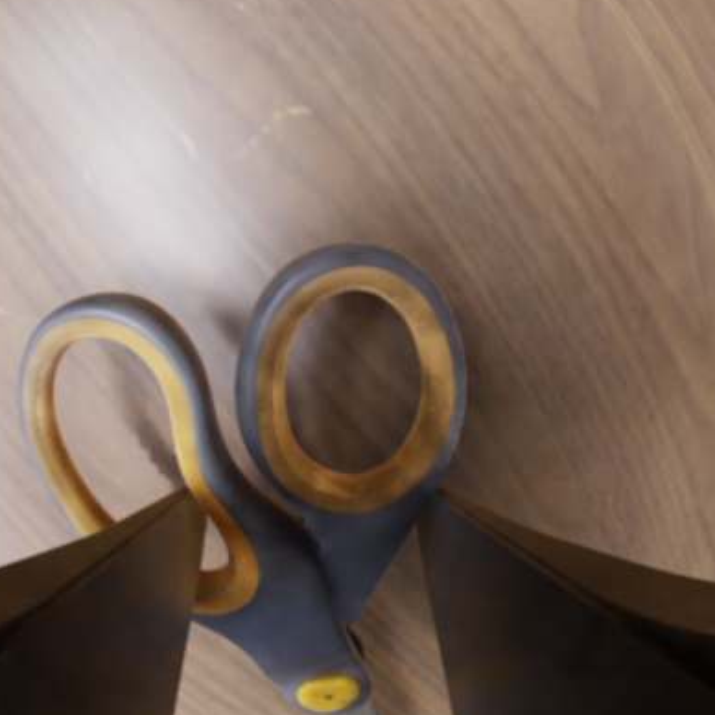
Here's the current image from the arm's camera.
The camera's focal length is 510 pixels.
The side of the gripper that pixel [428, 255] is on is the right.
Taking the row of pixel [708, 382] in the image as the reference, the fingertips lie below it.
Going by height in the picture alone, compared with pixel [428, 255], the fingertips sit lower.
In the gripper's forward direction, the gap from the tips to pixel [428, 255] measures 4.3 cm.
